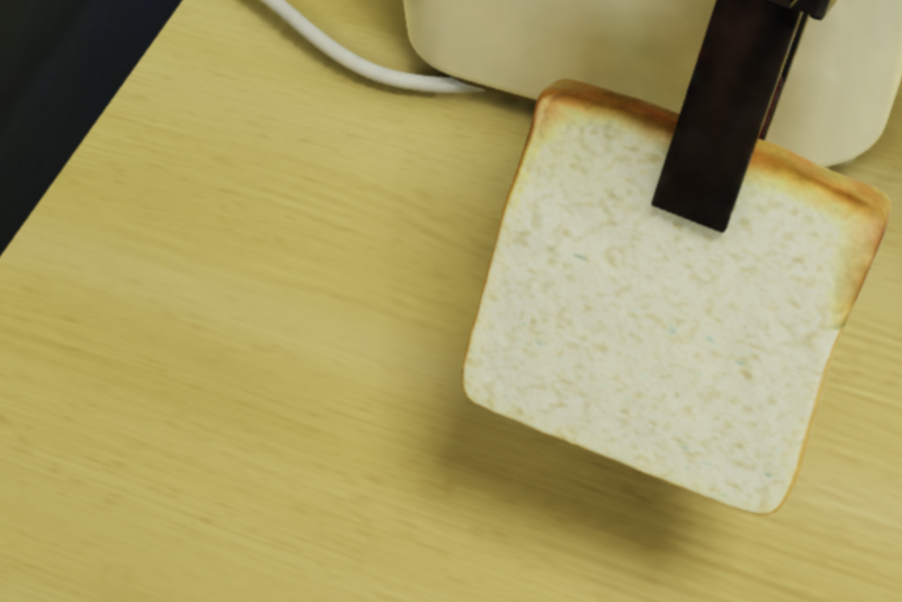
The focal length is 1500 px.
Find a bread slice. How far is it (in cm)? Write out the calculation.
Location: (745, 363)
Edge pixels: (496, 234), (833, 354)
Size in pixels = sqrt((833 - 496)**2 + (354 - 234)**2) = 358 px
Actual size ~ 10.6 cm
Distance from the camera = focal length * actual size / size in pixels = 1500 * 10.6 / 358 = 44.4 cm
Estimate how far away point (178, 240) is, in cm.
65.3
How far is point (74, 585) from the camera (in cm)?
55.9
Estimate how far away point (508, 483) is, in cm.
57.5
